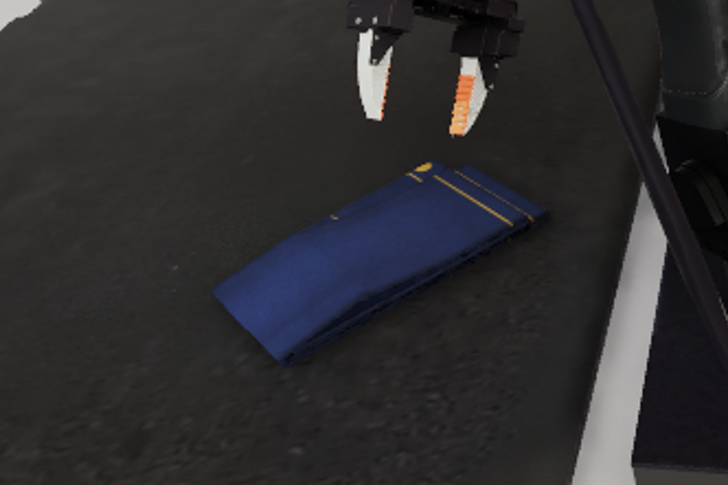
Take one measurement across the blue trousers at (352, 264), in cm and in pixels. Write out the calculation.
Actual size ~ 25.6 cm
Edges: (244, 326), (498, 182)
Apparent size = sqrt((498 - 244)**2 + (326 - 182)**2) = 292 px
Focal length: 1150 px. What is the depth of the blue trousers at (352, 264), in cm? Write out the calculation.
Distance from the camera = focal length * actual size / apparent size = 1150 * 25.6 / 292 = 100.8 cm
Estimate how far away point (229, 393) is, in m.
0.891
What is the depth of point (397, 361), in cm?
86.5
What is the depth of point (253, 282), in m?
0.973
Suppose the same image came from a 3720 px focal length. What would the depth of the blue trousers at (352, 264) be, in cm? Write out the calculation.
Distance from the camera = focal length * actual size / apparent size = 3720 * 25.6 / 292 = 326.1 cm
